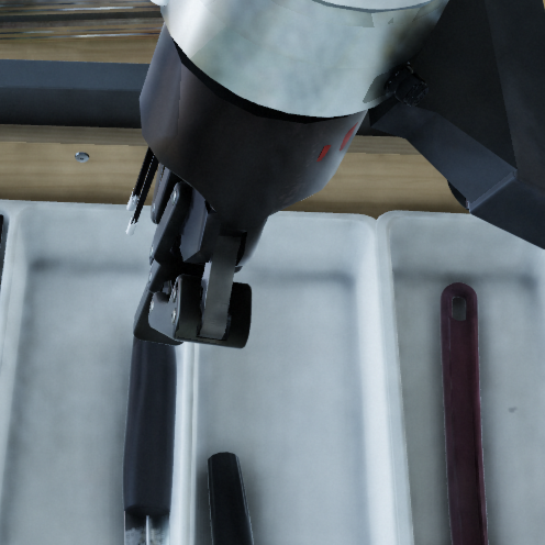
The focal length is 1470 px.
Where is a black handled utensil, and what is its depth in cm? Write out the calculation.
Position in the image: (155, 359)
Edge pixels: (123, 513), (170, 515)
Size in the image = sqrt((170 - 123)^2 + (515 - 513)^2) = 47 px
True size ≈ 2.2 cm
Distance from the camera = focal length * true size / size in the image = 1470 * 2.2 / 47 = 68.8 cm
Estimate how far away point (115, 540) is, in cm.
69.3
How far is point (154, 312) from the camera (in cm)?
56.1
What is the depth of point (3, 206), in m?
0.763
